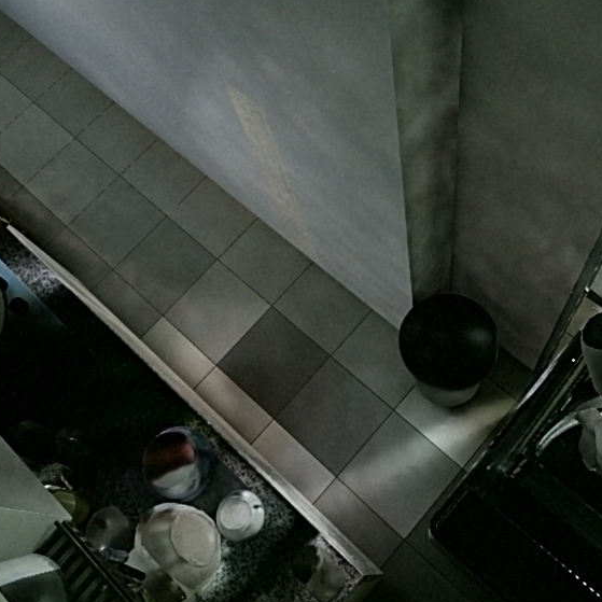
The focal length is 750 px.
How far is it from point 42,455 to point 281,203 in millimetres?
1074

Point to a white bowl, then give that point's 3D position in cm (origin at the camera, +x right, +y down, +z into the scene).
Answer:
(234,521), at (-15.2, 50.5, 175.1)

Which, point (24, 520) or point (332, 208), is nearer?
point (24, 520)

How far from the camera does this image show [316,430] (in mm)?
2637

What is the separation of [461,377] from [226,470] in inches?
29.32

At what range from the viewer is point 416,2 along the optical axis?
3.660ft

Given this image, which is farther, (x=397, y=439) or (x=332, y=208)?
(x=397, y=439)

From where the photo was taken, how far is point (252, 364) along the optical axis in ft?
9.043

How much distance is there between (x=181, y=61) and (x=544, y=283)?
1.147 metres

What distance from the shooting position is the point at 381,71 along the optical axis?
1232 millimetres

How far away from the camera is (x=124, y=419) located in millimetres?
1941

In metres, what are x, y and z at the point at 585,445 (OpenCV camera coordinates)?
(0.641, 0.325, 1.681)

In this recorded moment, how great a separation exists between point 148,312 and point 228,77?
127.7 cm

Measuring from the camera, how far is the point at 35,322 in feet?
6.794

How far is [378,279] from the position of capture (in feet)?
7.695

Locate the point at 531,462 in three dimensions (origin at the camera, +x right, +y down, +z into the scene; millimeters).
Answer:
(378, 264, 1226)

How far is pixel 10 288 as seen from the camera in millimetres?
2120

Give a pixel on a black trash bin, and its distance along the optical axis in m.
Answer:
[457, 345], 2.179 m

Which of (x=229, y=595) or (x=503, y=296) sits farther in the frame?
(x=503, y=296)
